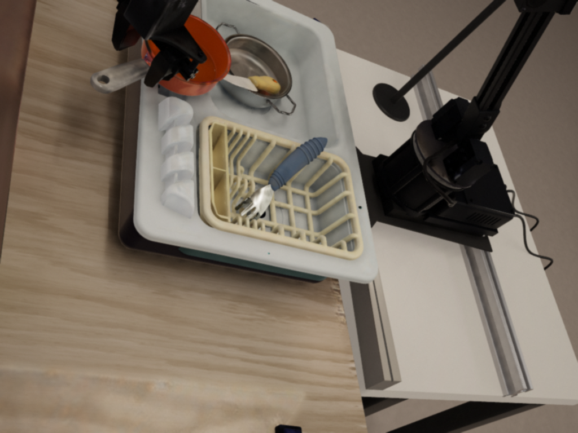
<question>Less than 600 millimetres from the camera: is that where the yellow handled knife at (248,84) is? Return a boolean.</question>
<answer>false</answer>
<question>The yellow dish rack at (211,179) — depth in millimeters?</question>
<answer>591 millimetres</answer>
<question>What's the depth of the blue handled utensil at (285,172) in this frame in millimeters?</question>
<answer>662 millimetres</answer>
